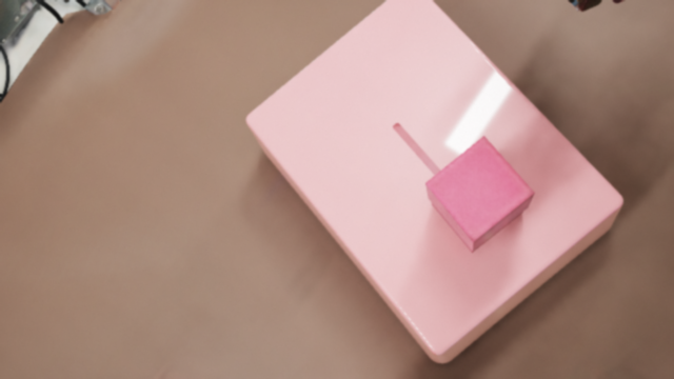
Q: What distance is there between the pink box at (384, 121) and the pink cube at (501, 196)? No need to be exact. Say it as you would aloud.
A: seven inches
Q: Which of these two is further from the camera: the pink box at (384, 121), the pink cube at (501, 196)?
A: the pink box
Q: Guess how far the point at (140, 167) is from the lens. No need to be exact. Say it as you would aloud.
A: thirty-four inches
